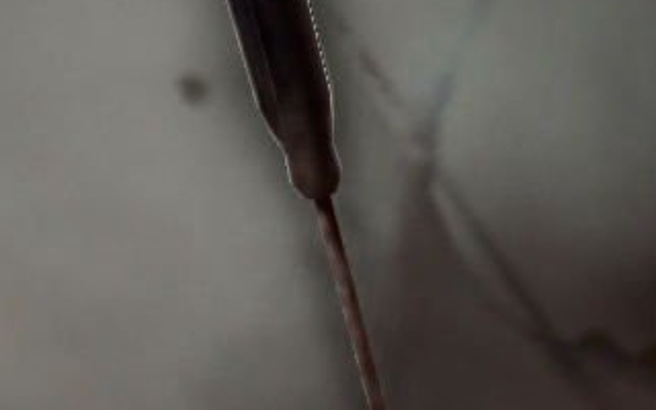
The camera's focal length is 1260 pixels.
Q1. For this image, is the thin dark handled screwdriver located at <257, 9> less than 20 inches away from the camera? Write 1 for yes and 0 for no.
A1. 1

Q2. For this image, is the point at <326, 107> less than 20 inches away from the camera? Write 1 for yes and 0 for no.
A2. 1

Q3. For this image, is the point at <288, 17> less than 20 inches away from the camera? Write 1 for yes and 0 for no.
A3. 1

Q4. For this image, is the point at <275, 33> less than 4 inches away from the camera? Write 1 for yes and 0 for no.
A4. 0

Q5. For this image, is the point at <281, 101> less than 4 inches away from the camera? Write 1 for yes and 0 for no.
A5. 0

